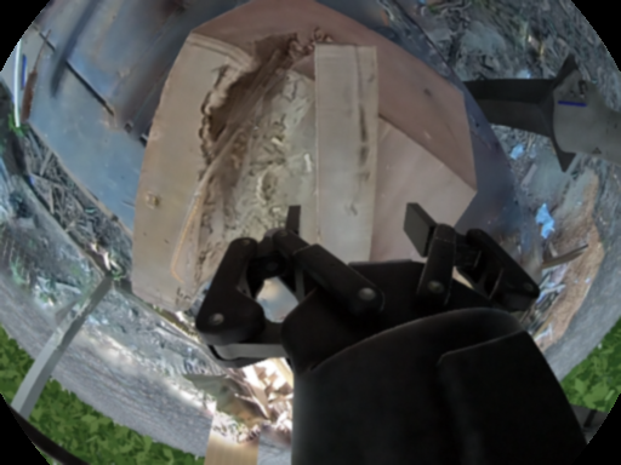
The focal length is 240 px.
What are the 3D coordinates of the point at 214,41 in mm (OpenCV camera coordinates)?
(-81, -161, 146)

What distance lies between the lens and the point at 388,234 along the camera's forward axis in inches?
9.28

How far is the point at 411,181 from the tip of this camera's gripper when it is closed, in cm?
8.1

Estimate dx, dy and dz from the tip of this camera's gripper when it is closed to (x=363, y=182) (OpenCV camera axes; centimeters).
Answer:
(1.2, -2.5, 1.7)

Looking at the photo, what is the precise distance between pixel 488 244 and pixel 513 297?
39mm

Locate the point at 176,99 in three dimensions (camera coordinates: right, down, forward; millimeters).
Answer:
(-120, -118, 169)

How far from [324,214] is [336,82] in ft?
0.354

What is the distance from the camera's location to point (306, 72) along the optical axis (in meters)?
0.164

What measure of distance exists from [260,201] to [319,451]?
205 millimetres

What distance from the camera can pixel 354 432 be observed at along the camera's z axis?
0.030 metres

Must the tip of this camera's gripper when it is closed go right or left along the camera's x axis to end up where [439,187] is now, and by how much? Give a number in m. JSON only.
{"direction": "right", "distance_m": 0.096}

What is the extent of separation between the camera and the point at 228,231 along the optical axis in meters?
0.239

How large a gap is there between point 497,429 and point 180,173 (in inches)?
9.93

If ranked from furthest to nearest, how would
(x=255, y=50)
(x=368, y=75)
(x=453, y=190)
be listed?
(x=453, y=190), (x=255, y=50), (x=368, y=75)

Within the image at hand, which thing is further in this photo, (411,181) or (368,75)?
(411,181)

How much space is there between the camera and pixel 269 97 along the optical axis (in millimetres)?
175

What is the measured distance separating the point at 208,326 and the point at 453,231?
123mm

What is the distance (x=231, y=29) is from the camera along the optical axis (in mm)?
153

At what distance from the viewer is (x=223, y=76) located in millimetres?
169

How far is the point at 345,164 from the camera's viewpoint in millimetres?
182

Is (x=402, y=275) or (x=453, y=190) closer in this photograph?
(x=402, y=275)

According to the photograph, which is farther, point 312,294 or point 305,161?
point 305,161

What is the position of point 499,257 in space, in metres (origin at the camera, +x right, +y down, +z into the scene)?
(0.091, 0.012, 0.091)

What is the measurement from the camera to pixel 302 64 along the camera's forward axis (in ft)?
0.544

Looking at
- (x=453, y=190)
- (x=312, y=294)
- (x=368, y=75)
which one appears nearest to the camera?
(x=312, y=294)

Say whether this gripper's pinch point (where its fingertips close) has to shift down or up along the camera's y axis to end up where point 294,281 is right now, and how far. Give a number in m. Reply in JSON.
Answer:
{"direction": "down", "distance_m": 0.041}

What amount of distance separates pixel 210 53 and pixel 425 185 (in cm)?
22.9
